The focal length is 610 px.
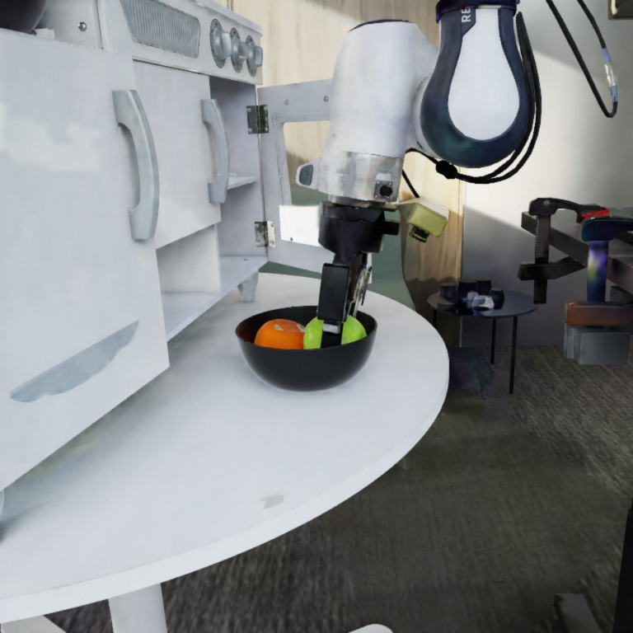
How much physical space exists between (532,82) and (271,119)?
555 millimetres

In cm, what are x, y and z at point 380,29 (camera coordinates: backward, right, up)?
(-58.8, 6.2, 27.8)

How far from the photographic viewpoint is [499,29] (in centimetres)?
52.1

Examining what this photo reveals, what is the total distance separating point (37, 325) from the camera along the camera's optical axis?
0.436 metres

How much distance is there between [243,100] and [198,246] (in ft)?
1.039

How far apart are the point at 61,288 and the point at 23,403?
0.090 meters

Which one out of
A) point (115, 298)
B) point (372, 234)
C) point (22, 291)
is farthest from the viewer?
point (372, 234)

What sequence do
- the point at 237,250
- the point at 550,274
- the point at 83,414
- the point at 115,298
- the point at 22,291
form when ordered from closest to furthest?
1. the point at 22,291
2. the point at 83,414
3. the point at 115,298
4. the point at 550,274
5. the point at 237,250

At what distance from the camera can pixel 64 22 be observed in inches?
21.07

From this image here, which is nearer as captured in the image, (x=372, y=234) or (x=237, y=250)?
(x=372, y=234)

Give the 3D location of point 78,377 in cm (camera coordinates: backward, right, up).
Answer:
(-48.2, -18.9, -4.9)

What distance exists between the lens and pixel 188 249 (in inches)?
33.15

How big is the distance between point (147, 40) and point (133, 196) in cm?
17.8

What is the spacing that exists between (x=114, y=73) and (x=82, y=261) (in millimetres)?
165

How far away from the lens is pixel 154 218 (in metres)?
0.538

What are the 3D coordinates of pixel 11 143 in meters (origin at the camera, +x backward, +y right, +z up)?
(-0.406, -0.204, 0.116)

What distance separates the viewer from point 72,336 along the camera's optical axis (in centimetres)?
47.3

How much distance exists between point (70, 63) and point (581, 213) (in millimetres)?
651

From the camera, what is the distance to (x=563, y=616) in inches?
46.77

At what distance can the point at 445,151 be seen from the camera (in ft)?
1.813

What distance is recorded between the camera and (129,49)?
1.882 feet

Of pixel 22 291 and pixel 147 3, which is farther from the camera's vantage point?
pixel 147 3

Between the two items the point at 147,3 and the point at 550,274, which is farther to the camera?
the point at 550,274
